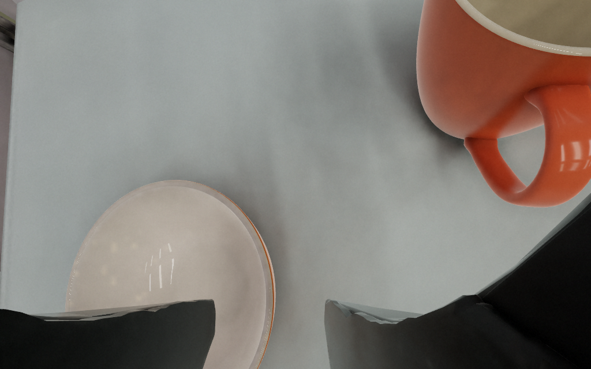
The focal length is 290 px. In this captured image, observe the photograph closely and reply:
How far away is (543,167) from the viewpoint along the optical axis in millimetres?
88

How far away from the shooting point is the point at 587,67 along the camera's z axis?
0.081 metres

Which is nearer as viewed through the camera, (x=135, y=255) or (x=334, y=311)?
(x=334, y=311)

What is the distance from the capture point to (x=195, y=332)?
0.084 meters

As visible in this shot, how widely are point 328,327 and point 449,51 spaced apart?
4.12 inches

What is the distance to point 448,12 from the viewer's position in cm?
9.4

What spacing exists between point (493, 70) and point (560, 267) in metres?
0.103

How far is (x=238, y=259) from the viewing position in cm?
18.7

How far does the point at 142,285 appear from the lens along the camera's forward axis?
0.188 m

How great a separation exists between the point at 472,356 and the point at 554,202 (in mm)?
104

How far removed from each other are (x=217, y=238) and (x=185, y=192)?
0.144 feet

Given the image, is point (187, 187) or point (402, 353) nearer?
point (402, 353)

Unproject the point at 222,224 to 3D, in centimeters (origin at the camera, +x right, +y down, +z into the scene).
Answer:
(-4.6, 2.5, 18.3)

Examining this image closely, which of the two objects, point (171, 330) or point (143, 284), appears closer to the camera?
point (171, 330)

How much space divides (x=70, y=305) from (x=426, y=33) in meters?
0.218

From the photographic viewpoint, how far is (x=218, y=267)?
0.626 ft

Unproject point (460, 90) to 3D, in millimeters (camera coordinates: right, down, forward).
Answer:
(66, -37, 116)

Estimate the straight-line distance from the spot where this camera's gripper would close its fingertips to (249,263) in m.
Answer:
0.084

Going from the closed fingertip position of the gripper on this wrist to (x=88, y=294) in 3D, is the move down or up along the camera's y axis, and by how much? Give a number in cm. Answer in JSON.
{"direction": "down", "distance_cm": 2.5}

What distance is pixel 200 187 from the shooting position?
5.92 inches

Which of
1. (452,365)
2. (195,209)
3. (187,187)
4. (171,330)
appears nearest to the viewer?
(452,365)

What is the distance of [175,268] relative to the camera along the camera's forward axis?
0.196 meters

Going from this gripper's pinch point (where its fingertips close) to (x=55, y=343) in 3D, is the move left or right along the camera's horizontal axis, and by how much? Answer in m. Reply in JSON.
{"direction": "left", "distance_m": 0.021}

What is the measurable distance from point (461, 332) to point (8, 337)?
1.71 inches

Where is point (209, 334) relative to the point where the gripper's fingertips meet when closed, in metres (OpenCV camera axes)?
(-0.019, 0.012, -0.003)

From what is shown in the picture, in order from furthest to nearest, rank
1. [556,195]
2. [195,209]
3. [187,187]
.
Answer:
[195,209], [187,187], [556,195]

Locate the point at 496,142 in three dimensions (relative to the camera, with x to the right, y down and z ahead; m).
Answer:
(0.106, -0.022, 0.153)
